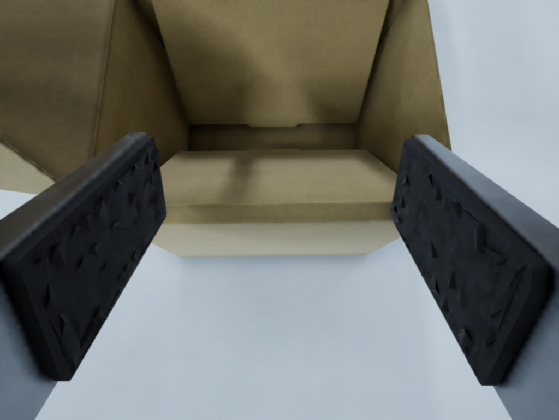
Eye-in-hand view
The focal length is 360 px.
- What is the distance between the camera and the point at <308, 397> (centimetres)? No need to be exact. Number only.
= 17
- What is the distance between the camera and the point at <79, 414> (centimetres)? No need to be exact. Number only.
= 17
- What is the distance between the camera and the point at <108, 174> (centimetres)? No need to be exact. Number only.
= 7
- What is the distance between the camera and the point at <236, 216> (centimetres)? No need to be exact. Number only.
= 11
